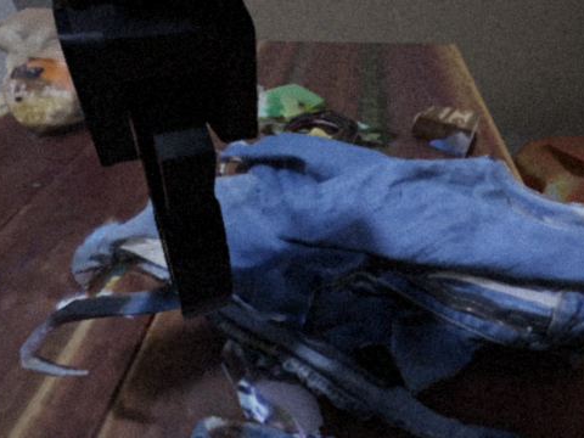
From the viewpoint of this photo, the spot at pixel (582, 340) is 284 mm away.
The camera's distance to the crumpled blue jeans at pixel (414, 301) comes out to 289 mm.
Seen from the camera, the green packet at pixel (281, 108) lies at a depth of 557 mm.
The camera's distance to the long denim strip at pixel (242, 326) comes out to 265 mm.
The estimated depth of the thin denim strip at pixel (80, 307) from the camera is 216 mm.
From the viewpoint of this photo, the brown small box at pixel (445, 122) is 475 mm away.
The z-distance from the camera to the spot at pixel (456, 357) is 285 mm.
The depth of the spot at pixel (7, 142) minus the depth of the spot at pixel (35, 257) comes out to 169 mm.
